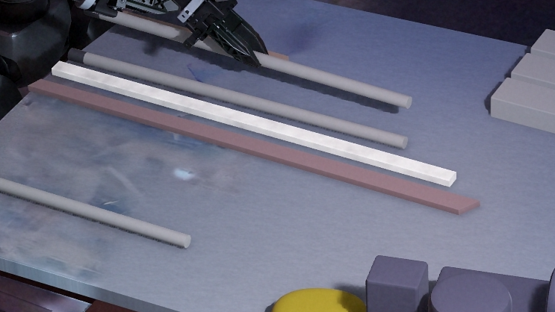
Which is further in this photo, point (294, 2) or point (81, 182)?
point (294, 2)

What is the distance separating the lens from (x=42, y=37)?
380.5 cm

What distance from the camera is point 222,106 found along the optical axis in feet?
11.60

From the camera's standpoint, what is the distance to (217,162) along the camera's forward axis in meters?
3.44

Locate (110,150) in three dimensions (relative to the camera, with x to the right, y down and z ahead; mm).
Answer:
(-205, -7, 3470)

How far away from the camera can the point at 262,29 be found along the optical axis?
3675 mm

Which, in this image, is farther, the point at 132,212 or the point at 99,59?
the point at 99,59

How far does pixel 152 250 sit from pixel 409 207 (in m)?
0.31

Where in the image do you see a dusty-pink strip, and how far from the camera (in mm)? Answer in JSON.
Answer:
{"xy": [115, 107], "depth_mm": 3529}

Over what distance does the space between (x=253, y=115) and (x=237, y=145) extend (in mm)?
61

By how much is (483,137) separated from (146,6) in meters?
0.45

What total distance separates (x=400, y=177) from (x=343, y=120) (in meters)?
0.12

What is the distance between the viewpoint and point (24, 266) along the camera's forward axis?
3.29 meters

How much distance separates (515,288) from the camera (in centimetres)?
313.7

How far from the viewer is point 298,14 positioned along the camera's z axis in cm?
370.0

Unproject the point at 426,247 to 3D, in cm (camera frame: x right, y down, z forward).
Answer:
(17.3, 10.6, 328.6)

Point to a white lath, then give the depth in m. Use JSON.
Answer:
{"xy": [351, 152], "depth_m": 3.426}

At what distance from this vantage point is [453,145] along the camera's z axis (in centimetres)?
344.7

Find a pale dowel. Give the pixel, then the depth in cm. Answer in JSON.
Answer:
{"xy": [269, 62], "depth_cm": 352.1}
